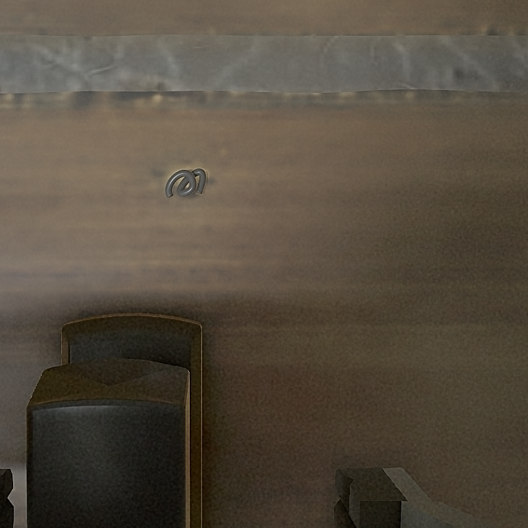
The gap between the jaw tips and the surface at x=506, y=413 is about 0.100m.
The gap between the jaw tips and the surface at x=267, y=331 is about 0.051m.
